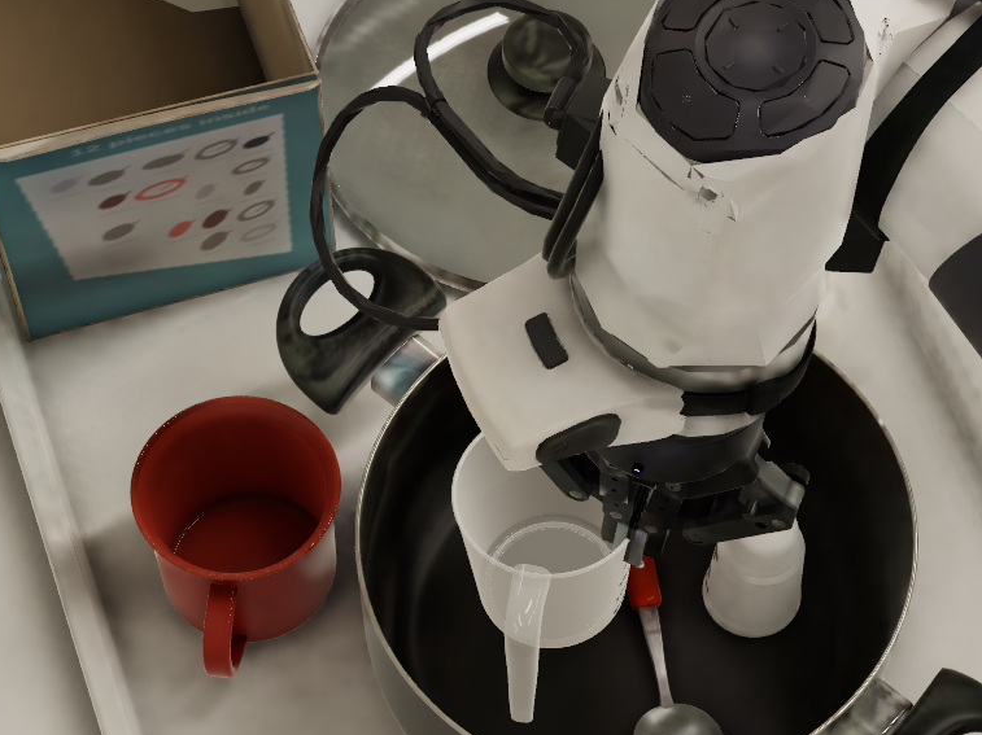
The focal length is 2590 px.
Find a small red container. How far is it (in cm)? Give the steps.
Location: (243, 466)
Edge pixels: (191, 405), (301, 624)
Apparent size = sqrt((301 - 191)^2 + (624 - 405)^2) = 245 px
Actual size: about 11.2 cm
Distance = focal length * actual size / apparent size = 2590 * 11.2 / 245 = 118.4 cm
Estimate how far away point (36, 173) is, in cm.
114.4
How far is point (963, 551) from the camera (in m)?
1.239
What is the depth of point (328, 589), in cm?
119.6
